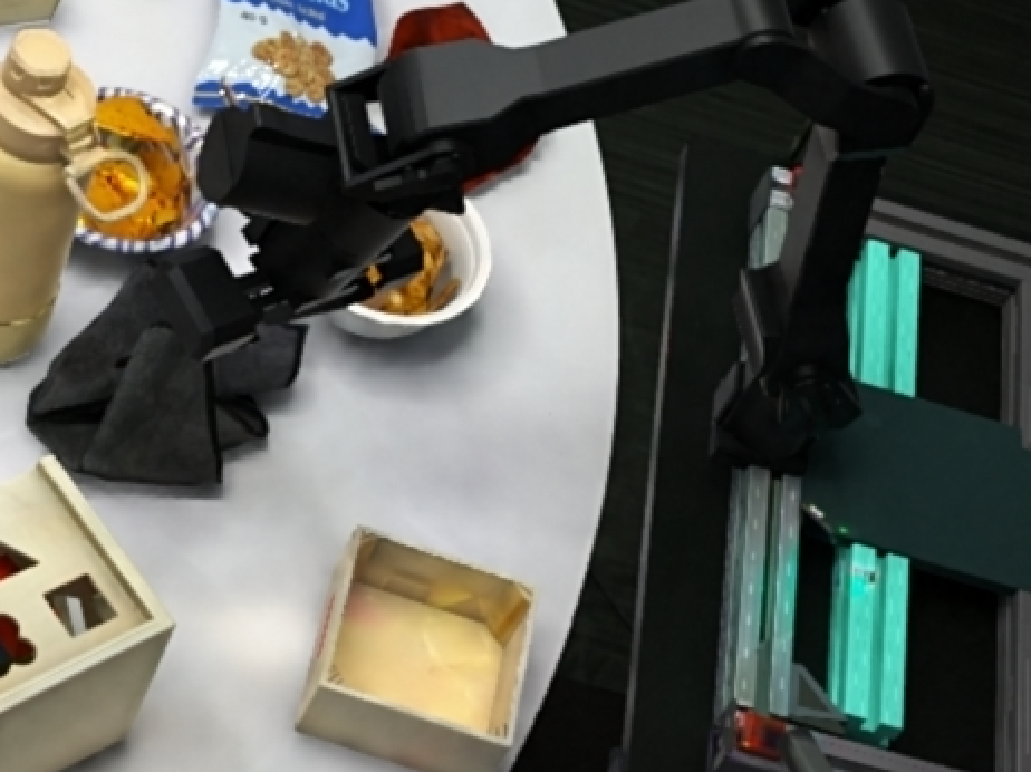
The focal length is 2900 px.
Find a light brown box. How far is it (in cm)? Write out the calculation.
Position in the image: (445, 652)
Endpoints: (389, 760), (454, 556)
Size in pixels = sqrt((454 - 389)^2 + (760 - 556)^2) = 214 px
Actual size: about 14.4 cm
Distance from the camera = focal length * actual size / size in pixels = 2900 * 14.4 / 214 = 195.1 cm
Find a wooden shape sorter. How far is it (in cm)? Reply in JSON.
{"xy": [97, 672], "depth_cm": 172.4}
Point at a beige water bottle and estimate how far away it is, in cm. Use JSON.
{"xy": [12, 193], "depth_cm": 183.6}
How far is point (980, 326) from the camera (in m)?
2.125
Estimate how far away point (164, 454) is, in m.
1.955
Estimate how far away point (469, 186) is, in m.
2.182
